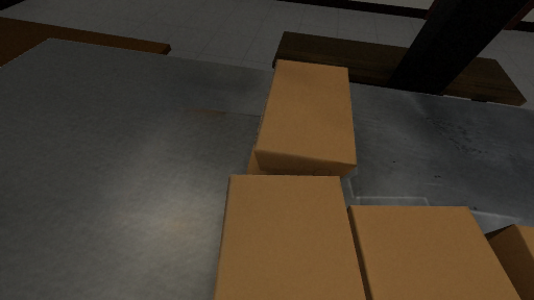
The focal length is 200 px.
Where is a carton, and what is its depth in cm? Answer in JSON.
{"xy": [320, 134], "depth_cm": 18.5}
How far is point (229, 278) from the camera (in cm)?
12.0
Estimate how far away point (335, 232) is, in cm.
13.6
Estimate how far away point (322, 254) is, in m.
0.129
